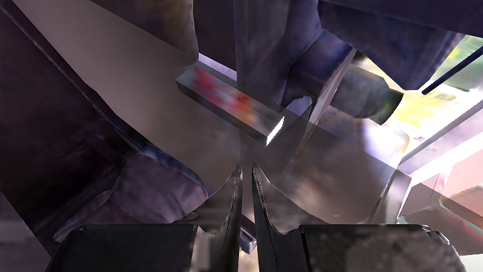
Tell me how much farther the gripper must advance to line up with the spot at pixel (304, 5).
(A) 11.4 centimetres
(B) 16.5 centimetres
B

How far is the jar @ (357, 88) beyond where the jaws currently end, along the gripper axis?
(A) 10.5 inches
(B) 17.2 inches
A

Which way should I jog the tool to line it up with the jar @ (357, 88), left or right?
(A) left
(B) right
B

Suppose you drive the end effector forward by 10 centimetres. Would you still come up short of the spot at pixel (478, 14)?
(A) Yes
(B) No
B

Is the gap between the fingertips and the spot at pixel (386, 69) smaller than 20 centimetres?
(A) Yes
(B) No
A

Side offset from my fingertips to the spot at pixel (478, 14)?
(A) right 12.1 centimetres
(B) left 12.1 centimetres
A

